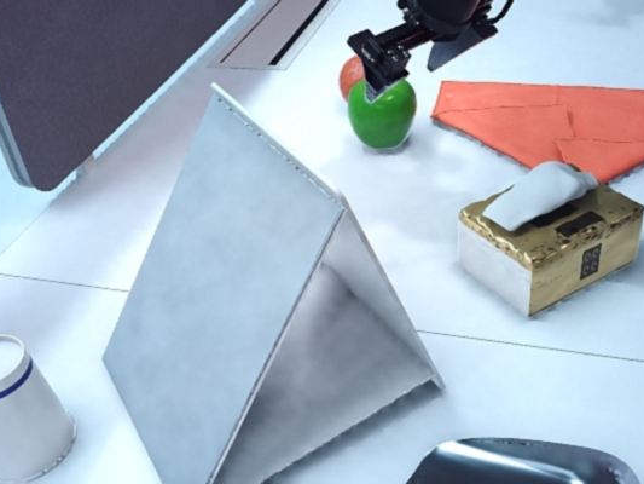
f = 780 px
By my estimate, the point at (x=256, y=405) is 0.60 m from the camera.
Along the optical axis, the point at (x=7, y=56) is offset behind the point at (x=562, y=235) by 0.13 m.
The distance between the lens and the grey folded board seen at (x=202, y=370) is 0.54 m.
The camera is separated from the orange cloth seen at (x=518, y=110) by 0.93 m.
